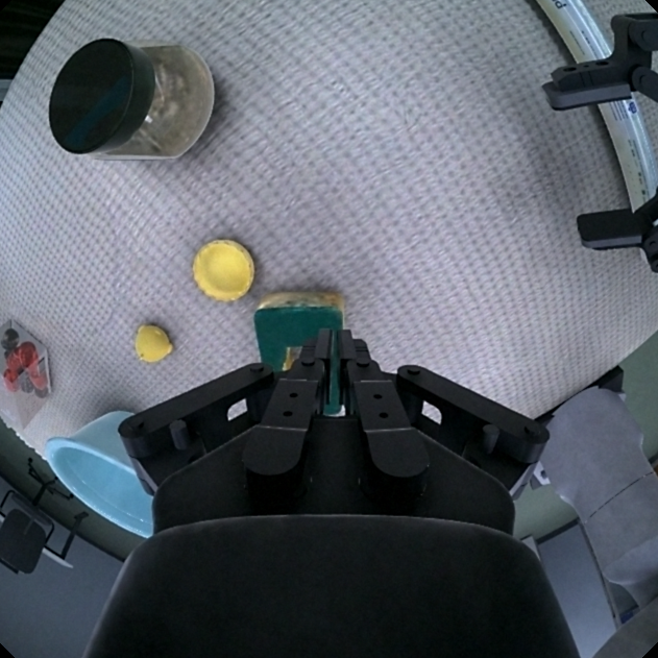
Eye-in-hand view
Q: The glass jar at [189, 79] or the small yellow cup at [217, 279], which one's closer? Return JSON.
A: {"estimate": "glass jar"}
Q: Please tell me the depth of pixel [349, 237] as seen from the camera. In meters, please. Return JSON.
A: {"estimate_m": 0.230}
Q: What depth would a depth sensor at the camera report for pixel [528, 200], in meters? Return JSON.
A: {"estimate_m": 0.207}
Q: Depth of pixel [451, 29] from the viewer, in meters? Return JSON.
A: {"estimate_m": 0.142}
Q: Can you tell how far pixel [256, 500] is from the camera, in meters? Return JSON.
A: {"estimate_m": 0.057}
